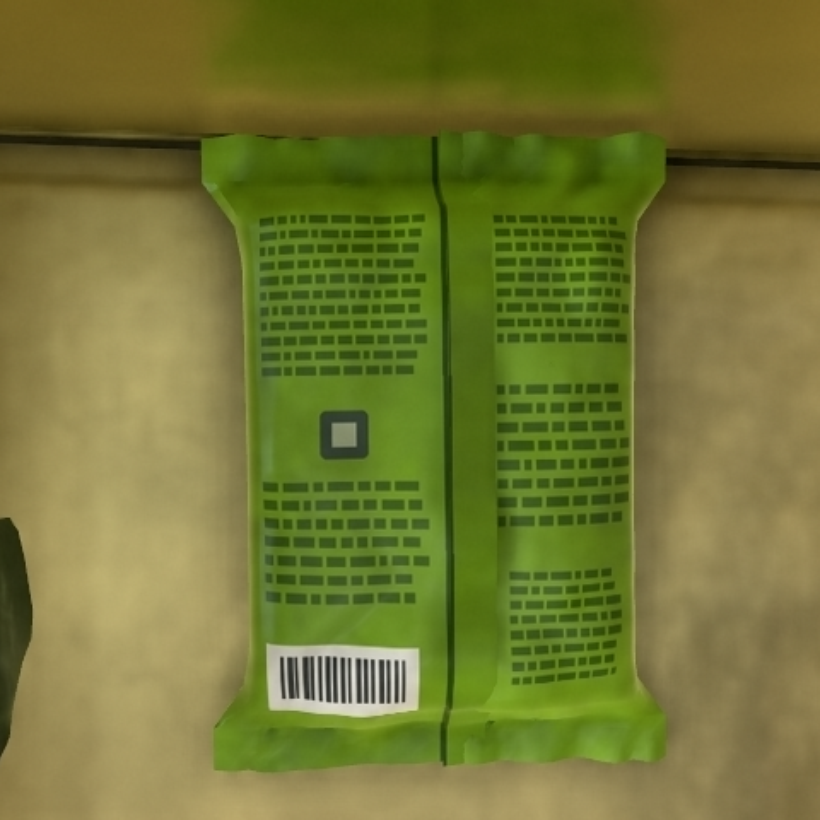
side offset from the jaws to the spot at pixel x=132, y=339 ... 6cm left
the green snack packet from gripper fingertips ... 5cm
the spot at pixel x=263, y=713 distance from fingertips ... 7cm
the spot at pixel x=234, y=58 distance (gripper tips) ... 9cm
the spot at pixel x=132, y=339 approach depth from the jaw tips ... 7cm
Gripper-view vertical move to the spot at pixel x=132, y=339 ... up
